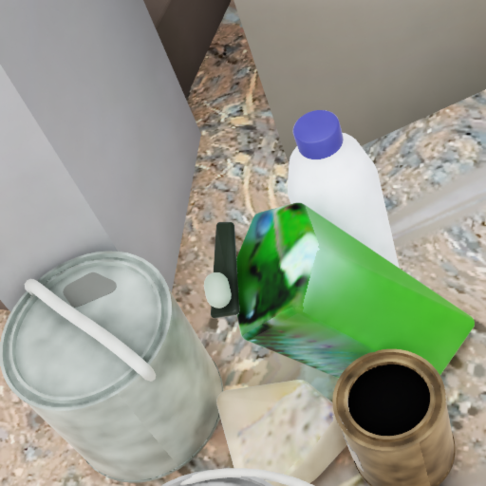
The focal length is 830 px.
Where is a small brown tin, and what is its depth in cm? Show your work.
Position in the image: (390, 414)
Edge pixels: (341, 429), (447, 410)
Apparent size = sqrt((447 - 341)^2 + (429 - 410)^2) = 108 px
Actual size ≈ 9.2 cm
Distance = focal length * actual size / apparent size = 830 * 9.2 / 108 = 70.7 cm
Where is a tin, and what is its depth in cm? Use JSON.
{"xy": [114, 384], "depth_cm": 73.6}
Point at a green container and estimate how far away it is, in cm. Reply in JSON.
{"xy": [303, 316], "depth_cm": 69.0}
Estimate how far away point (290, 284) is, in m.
0.69
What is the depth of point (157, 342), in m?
0.76
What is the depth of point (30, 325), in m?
0.81
